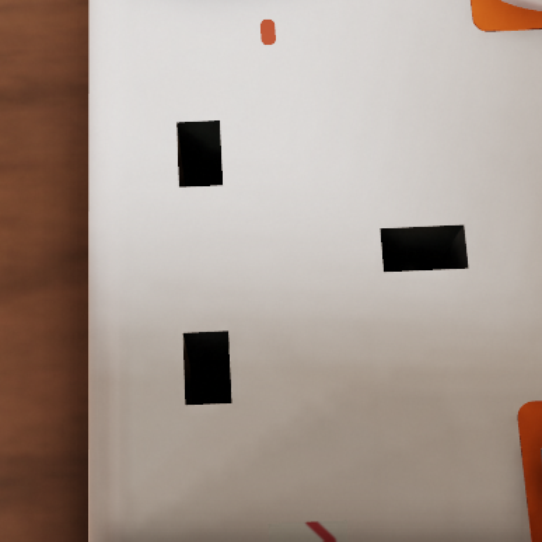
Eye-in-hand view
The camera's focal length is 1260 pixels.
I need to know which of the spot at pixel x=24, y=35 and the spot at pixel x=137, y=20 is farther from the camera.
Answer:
Of the spot at pixel x=24, y=35 and the spot at pixel x=137, y=20, the one with the larger depth is the spot at pixel x=24, y=35.
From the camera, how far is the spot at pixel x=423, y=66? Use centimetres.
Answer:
The spot at pixel x=423, y=66 sits 13.4 cm from the camera.
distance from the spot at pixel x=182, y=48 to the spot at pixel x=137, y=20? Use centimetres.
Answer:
From the spot at pixel x=182, y=48 to the spot at pixel x=137, y=20 it is 0.6 cm.
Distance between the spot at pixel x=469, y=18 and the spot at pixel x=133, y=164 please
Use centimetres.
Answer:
From the spot at pixel x=469, y=18 to the spot at pixel x=133, y=164 it is 3.9 cm.
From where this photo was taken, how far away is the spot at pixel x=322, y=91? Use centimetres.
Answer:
Relative to the camera, the spot at pixel x=322, y=91 sits at a depth of 13.3 cm.
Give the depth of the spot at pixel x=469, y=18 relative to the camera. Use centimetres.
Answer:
Relative to the camera, the spot at pixel x=469, y=18 sits at a depth of 13.5 cm.
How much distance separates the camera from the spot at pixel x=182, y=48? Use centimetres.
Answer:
The spot at pixel x=182, y=48 is at a depth of 13.4 cm.
